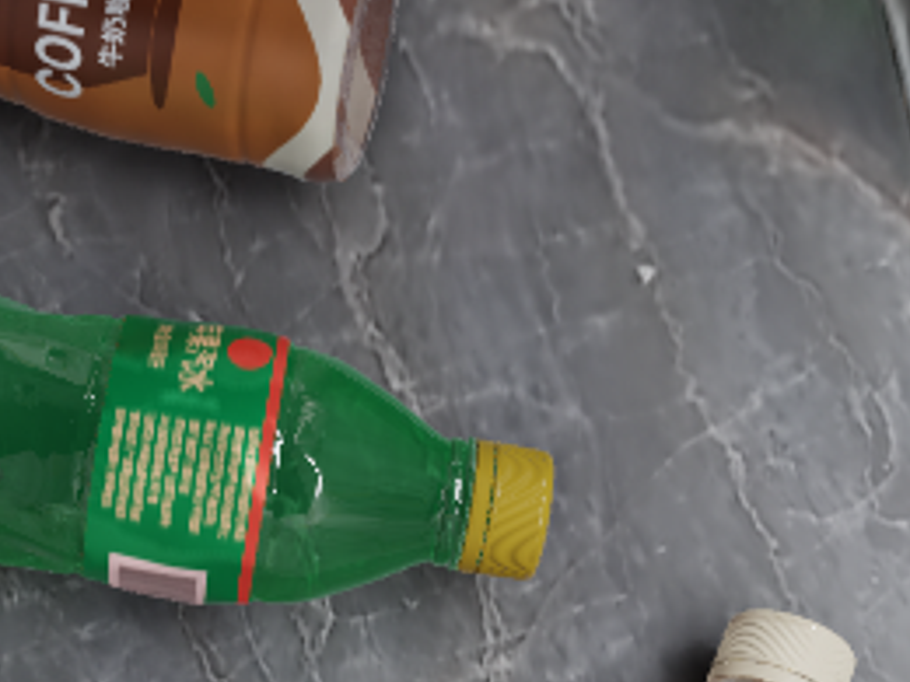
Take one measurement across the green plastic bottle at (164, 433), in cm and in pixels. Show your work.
Physical size ≈ 6.1 cm
Opposite edges: (142, 593), (181, 322)
Size in pixels = √((181 - 142)² + (593 - 322)²) = 274 px
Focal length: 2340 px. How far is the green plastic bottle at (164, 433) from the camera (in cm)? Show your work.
Depth = focal length × physical size / size in pixels = 2340 × 6.1 / 274 = 52.1 cm
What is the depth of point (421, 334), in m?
0.579
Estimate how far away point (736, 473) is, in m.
0.573
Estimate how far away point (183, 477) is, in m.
0.505
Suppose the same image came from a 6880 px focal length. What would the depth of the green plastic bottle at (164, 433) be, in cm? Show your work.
Depth = focal length × physical size / size in pixels = 6880 × 6.1 / 274 = 153.2 cm
